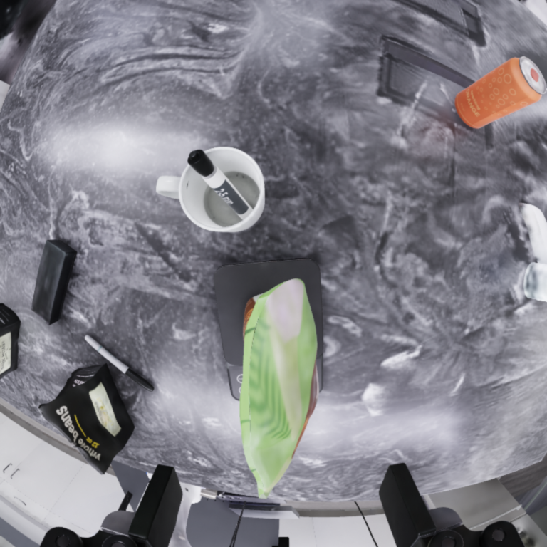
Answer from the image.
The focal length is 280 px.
In this image, the depth of the black rectangular block at (58, 253) is roughly 12.3 in.
The estimated distance from the smaller black packet at (94, 399) to the marker at (217, 180) is 13.4 in.
From the viewpoint of this photo, the green brown snack bag at (284, 412) is 5.8 in away.
Looking at the spot at pixel (406, 518) and the marker at (217, 180), the one further back is the marker at (217, 180).
Looking through the camera, the spot at pixel (397, 485) is about 3.0 in away.
